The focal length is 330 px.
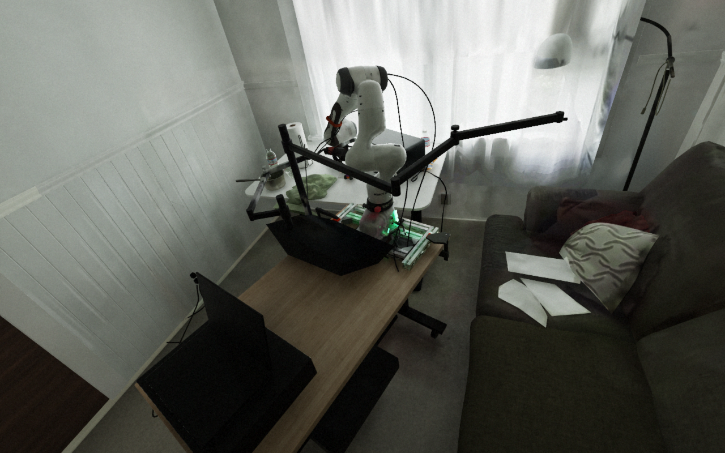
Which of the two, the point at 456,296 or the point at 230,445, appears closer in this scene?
the point at 230,445

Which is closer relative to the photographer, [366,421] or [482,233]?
[366,421]

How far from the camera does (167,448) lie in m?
1.649

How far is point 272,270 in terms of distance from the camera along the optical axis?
147.6 cm

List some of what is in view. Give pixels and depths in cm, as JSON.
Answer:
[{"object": "pale flat sheet", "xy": [555, 294], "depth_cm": 153.9}]

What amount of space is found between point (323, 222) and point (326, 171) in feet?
2.648

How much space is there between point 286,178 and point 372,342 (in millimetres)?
1394

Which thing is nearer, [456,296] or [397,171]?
[397,171]

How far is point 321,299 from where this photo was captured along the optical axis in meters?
1.297

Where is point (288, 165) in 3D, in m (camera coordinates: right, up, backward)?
(-0.374, 0.308, -1.651)

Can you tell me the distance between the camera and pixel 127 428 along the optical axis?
5.773ft

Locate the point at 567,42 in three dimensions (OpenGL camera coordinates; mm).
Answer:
(1040, 933, -1657)

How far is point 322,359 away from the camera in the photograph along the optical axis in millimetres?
1092

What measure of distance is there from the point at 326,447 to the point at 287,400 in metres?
0.567

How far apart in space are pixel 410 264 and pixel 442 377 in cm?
79.1

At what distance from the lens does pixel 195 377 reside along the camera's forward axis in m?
0.986

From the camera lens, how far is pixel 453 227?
2.680m

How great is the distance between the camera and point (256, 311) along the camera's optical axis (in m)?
0.884
